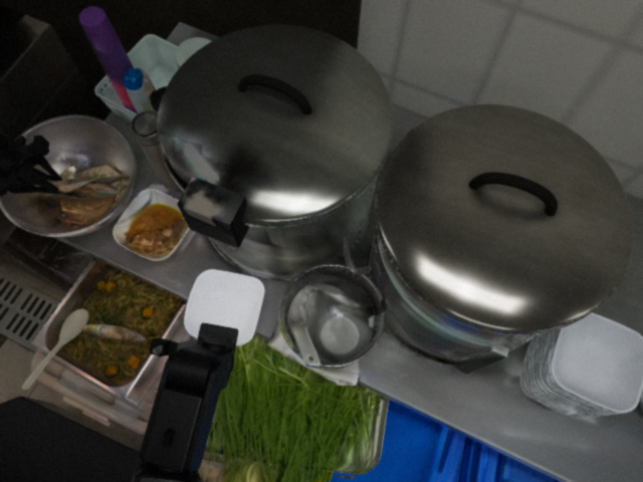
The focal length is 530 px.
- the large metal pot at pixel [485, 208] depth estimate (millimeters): 792
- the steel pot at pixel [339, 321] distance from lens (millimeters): 1045
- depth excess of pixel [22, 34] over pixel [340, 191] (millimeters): 501
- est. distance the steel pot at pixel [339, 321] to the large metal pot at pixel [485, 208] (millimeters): 390
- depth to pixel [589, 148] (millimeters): 863
